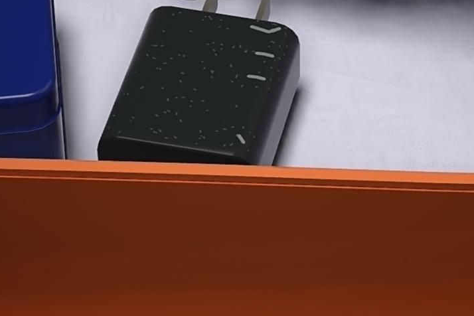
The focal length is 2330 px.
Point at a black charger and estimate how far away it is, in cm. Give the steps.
Location: (186, 93)
Edges: (126, 73), (299, 78)
Size in the image = √((299 - 126)² + (78 - 73)²) = 173 px
Real size ≈ 3.9 cm
Depth = focal length · real size / size in the image = 2330 · 3.9 / 173 = 52.5 cm
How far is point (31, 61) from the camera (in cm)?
48.6
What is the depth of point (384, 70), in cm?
52.7
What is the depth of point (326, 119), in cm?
51.6
